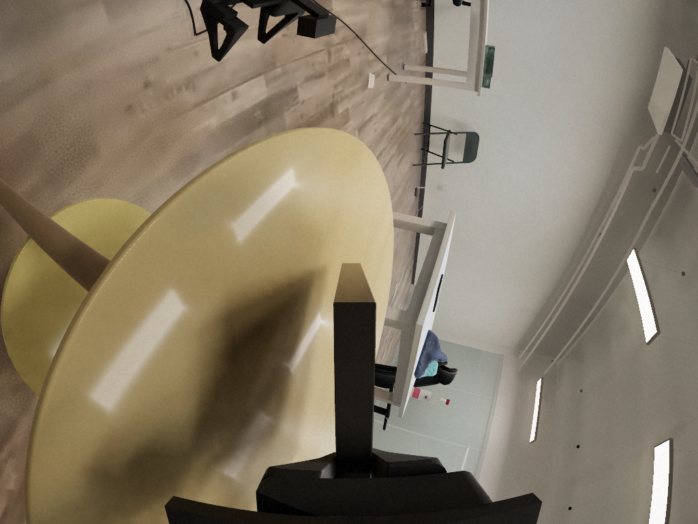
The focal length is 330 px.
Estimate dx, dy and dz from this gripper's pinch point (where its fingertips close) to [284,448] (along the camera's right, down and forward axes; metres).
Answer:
(-0.065, 0.075, 0.128)

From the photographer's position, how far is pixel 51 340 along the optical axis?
36.8 cm

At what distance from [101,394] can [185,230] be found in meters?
0.076

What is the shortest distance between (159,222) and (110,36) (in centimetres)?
83.6

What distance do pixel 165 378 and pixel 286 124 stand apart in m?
1.403

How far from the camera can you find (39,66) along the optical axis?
387mm

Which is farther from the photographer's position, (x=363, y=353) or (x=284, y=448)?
(x=284, y=448)

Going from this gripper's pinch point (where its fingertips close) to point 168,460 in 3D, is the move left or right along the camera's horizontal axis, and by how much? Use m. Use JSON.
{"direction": "left", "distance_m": 0.097}

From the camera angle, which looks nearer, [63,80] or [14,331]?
[14,331]

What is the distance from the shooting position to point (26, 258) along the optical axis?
31.4 cm

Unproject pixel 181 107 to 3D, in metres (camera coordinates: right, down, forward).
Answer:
(-0.496, -0.457, 0.819)

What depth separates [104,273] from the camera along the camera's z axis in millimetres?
95

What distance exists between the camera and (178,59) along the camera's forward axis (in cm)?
73.9

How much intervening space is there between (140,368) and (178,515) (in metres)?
0.071

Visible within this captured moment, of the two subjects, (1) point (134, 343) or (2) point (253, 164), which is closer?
(1) point (134, 343)

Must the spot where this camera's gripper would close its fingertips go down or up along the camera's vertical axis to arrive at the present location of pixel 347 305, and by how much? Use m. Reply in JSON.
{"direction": "up", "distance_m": 0.094}

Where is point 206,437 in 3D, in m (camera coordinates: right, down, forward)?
(-0.085, 0.104, 0.166)

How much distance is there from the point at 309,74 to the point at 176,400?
1.587 metres

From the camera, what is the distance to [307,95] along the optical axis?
143.3cm

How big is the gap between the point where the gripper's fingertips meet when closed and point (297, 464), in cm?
6.6

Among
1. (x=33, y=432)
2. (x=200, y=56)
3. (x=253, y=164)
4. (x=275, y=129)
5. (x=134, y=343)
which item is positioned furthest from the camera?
(x=275, y=129)

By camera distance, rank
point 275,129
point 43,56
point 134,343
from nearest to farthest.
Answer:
point 134,343
point 43,56
point 275,129

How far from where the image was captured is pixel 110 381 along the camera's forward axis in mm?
99

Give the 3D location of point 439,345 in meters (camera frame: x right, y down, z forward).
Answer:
(0.413, 0.382, 1.440)

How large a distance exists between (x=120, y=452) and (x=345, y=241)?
0.824ft

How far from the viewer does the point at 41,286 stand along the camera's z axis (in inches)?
13.54

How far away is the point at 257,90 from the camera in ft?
3.629
